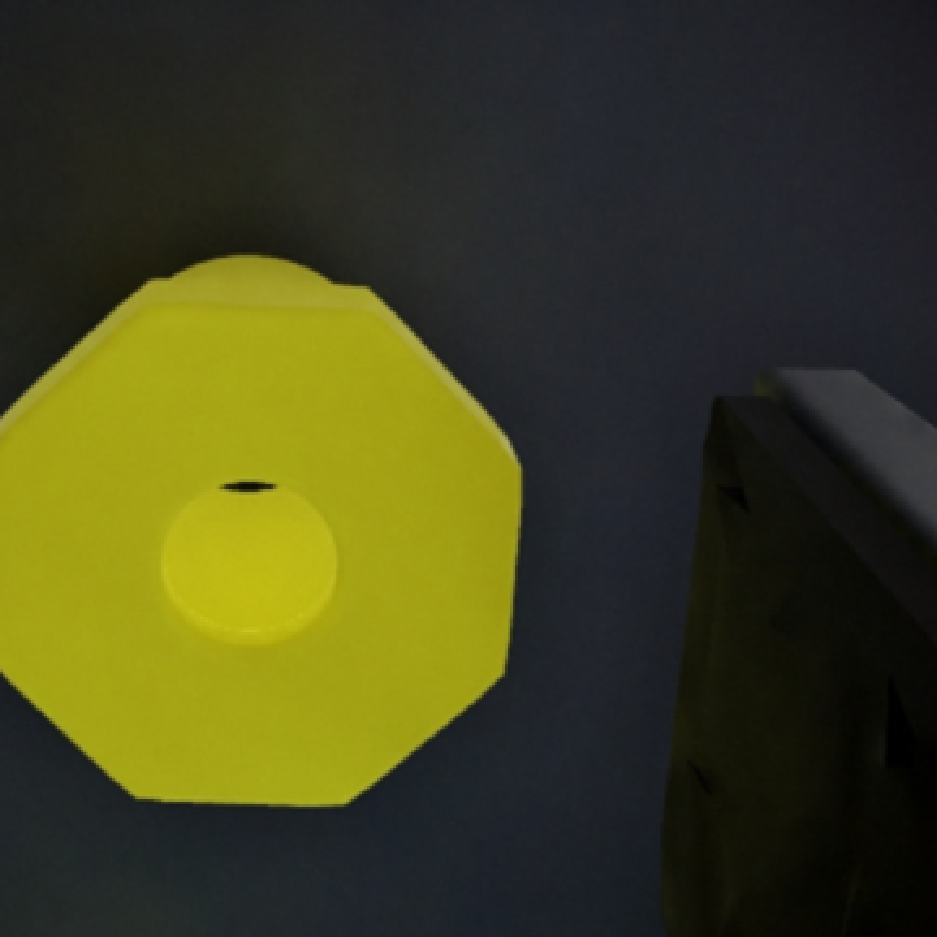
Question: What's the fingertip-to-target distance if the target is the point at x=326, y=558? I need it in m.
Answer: 0.018 m

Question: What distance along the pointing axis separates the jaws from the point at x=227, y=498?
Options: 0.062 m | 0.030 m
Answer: 0.030 m

